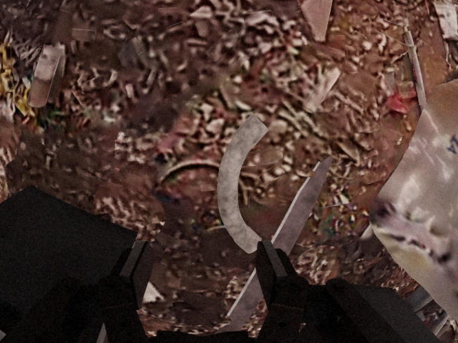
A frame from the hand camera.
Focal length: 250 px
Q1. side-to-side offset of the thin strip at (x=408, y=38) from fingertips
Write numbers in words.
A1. two hundred forty-nine millimetres to the right

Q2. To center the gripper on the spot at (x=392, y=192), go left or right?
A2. right

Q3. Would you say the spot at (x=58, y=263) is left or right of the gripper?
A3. left

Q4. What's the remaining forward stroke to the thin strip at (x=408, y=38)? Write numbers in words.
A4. one hundred twelve millimetres

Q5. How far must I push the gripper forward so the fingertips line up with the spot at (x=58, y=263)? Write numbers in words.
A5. twenty-three millimetres

